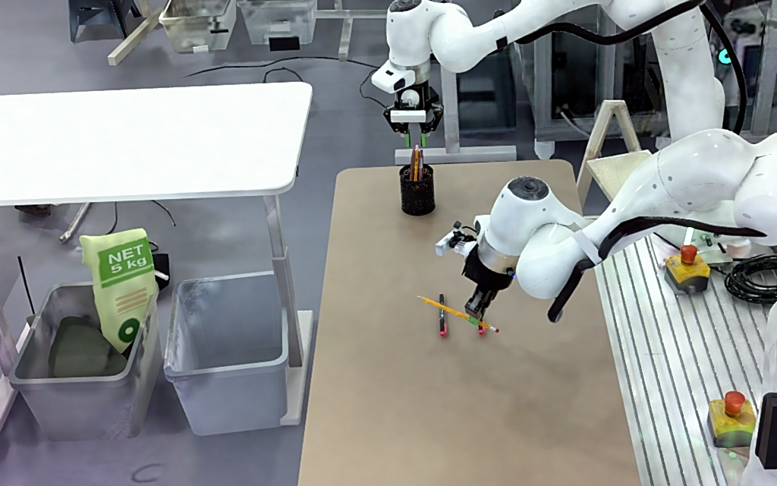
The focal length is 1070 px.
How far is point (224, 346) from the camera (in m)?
3.545
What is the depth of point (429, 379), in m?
2.087
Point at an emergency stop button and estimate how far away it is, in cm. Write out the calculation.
Position in the image: (690, 276)
Edge pixels: (675, 255), (698, 292)
Size in the image = √((698 − 675)² + (292 − 255)²) = 44 px
Actual size ≈ 9.9 cm
Depth = focal length × actual size / size in the image = 1070 × 9.9 / 44 = 240.8 cm
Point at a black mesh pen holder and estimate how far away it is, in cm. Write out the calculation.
Position in the image: (407, 194)
Edge pixels: (400, 190), (434, 189)
Size in the image = √((434 − 400)² + (190 − 189)²) = 34 px
Actual size ≈ 7.9 cm
Depth = focal length × actual size / size in the image = 1070 × 7.9 / 34 = 248.6 cm
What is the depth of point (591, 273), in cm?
232.6
